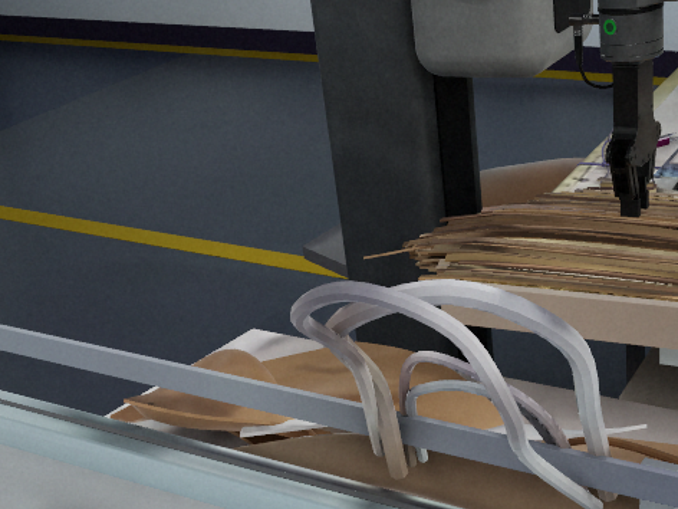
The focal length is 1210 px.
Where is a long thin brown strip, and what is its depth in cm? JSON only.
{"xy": [520, 246], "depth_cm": 121.7}
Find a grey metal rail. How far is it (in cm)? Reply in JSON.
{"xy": [17, 337], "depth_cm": 101.3}
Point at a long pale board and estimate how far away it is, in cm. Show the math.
Pixel: (589, 309)
Edges: (672, 349), (676, 302)
Apparent size = sqrt((676 - 672)**2 + (349 - 302)**2) = 47 px
Physical size ~ 4.4 cm
Depth = focal length * physical size / apparent size = 1210 * 4.4 / 47 = 113.3 cm
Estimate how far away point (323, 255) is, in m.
2.635
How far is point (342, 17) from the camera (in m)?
1.587
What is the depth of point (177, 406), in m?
0.961
